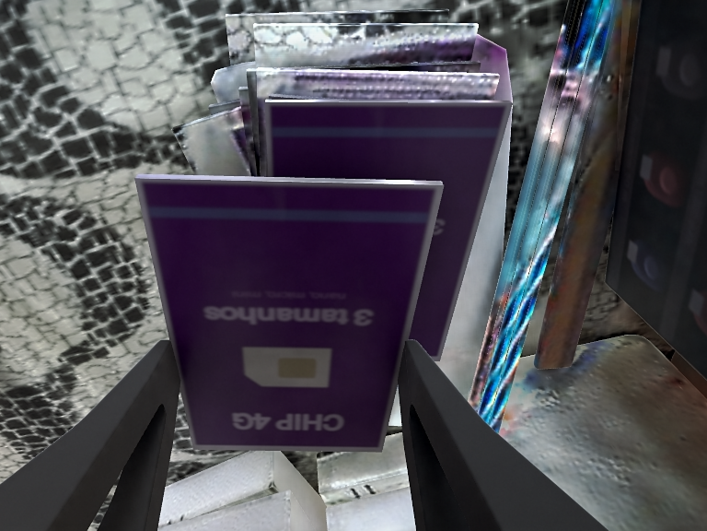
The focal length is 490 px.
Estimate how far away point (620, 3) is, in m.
0.127
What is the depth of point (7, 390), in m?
0.210
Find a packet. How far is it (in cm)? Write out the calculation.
Location: (316, 322)
Endpoints: (164, 311), (413, 317)
Apparent span = sqrt((413 - 164)^2 + (317 - 311)^2) = 249 px
True span: about 5.7 cm
Distance = focal length * true span / apparent span = 490 * 5.7 / 249 = 11.2 cm
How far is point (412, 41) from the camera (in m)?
0.125
